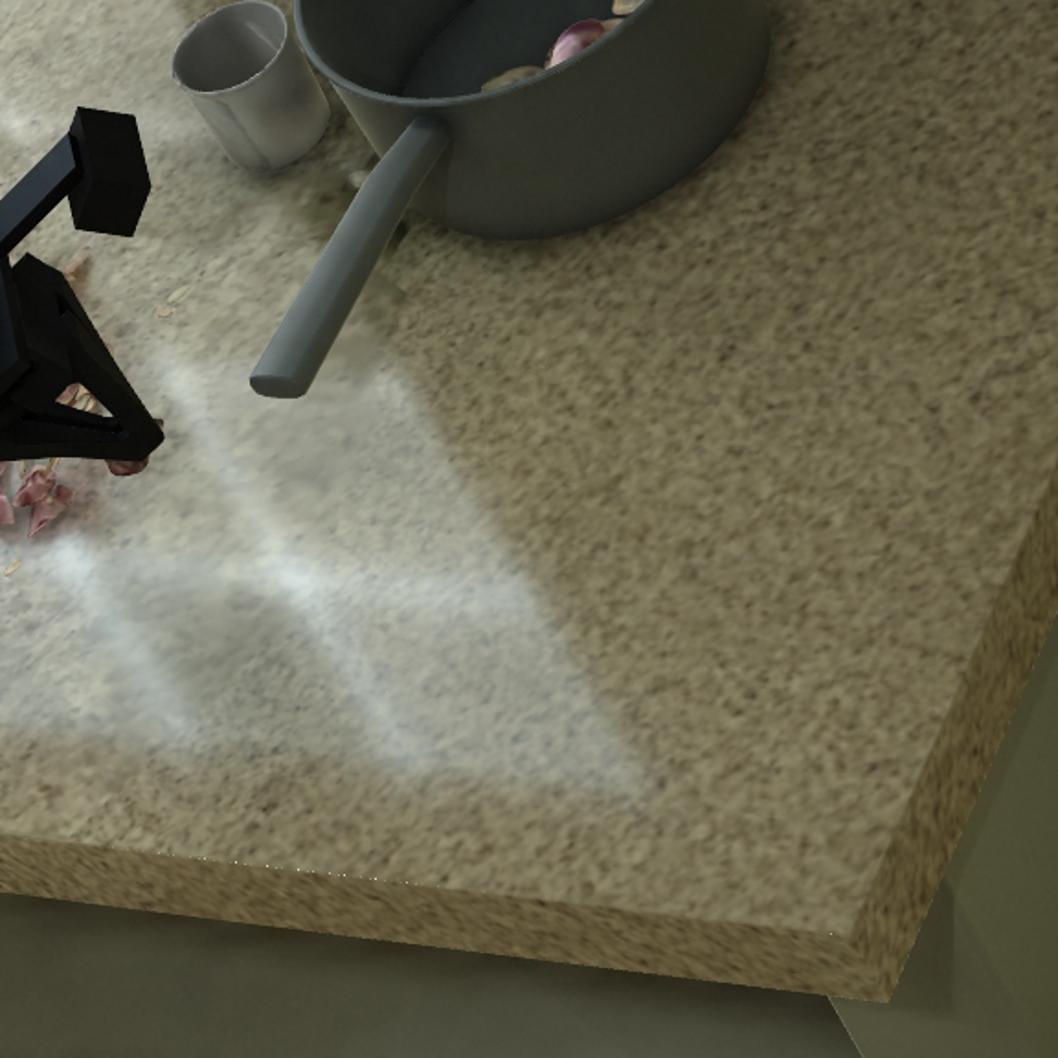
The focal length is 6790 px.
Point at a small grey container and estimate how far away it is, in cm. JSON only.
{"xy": [274, 87], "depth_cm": 267.0}
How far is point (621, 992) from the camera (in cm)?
295.5
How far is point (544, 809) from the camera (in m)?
2.413
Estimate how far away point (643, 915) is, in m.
2.365
